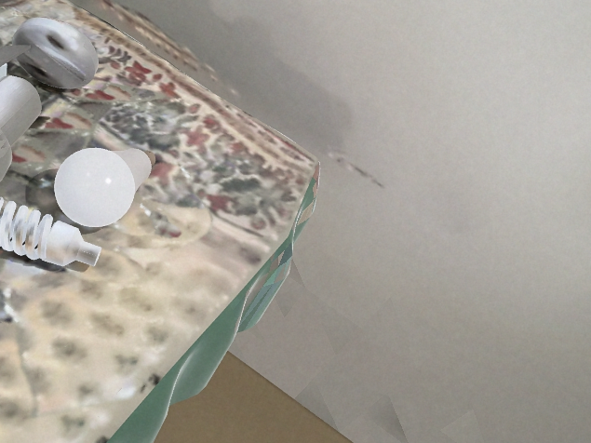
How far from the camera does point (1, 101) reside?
29.35 inches

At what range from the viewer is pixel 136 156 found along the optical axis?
79.9 centimetres

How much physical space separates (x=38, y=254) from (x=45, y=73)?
0.27 m

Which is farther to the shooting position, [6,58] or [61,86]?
[61,86]

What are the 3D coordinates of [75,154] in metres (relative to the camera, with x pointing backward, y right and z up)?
(-0.738, -0.241, 0.074)

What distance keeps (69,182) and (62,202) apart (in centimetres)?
2.5

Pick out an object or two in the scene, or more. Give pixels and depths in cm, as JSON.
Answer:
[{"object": "white spotlight fixture", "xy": [64, 60], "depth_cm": 82.7}, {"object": "white spiral cfl bulb", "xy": [69, 238], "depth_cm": 70.7}]

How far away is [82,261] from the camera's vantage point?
2.379 ft

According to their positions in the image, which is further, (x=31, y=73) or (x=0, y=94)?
(x=31, y=73)

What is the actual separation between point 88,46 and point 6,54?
9.4 centimetres

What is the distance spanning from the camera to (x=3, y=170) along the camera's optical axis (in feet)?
2.37

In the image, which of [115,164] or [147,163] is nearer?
[115,164]

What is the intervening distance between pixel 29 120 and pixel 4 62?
0.248 feet

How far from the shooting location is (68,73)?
0.85 meters

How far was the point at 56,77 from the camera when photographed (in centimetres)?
85.6

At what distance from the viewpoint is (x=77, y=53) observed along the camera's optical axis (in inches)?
32.10

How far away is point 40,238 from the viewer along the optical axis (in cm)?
69.7

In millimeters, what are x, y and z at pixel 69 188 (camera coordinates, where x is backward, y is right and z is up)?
(-720, -242, 35)
